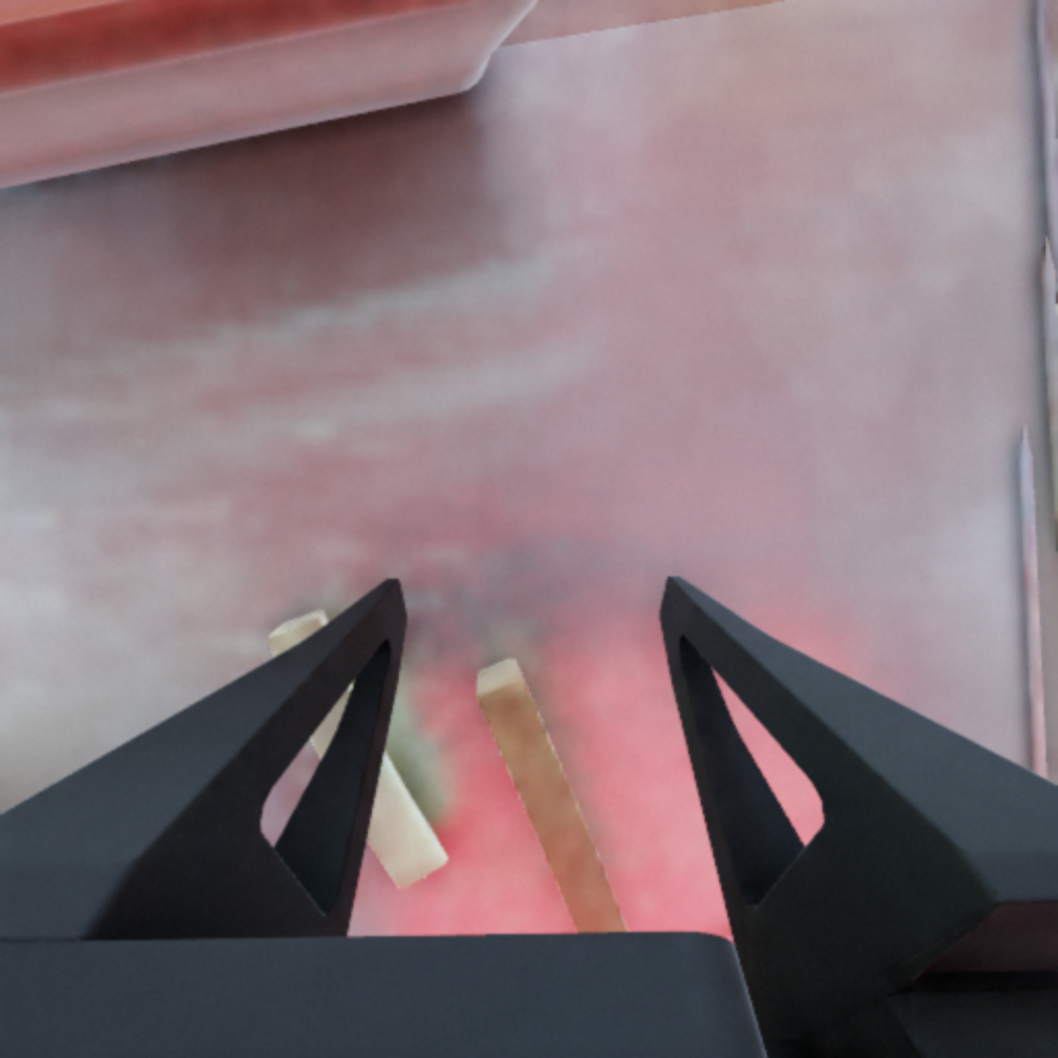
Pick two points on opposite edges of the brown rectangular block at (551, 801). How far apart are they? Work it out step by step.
Actual size ≈ 1.3 cm
Edges: (527, 812), (572, 792)
Size in pixels = √((572 − 527)² + (812 − 792)²) = 49 px
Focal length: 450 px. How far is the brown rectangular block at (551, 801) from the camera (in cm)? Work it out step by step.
Depth = focal length × actual size / size in pixels = 450 × 1.3 / 49 = 11.9 cm
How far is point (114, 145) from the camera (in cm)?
11.1
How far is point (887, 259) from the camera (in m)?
0.140
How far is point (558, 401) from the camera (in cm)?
13.8
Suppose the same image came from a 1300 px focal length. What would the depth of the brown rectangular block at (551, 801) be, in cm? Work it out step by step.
Depth = focal length × actual size / size in pixels = 1300 × 1.3 / 49 = 34.5 cm
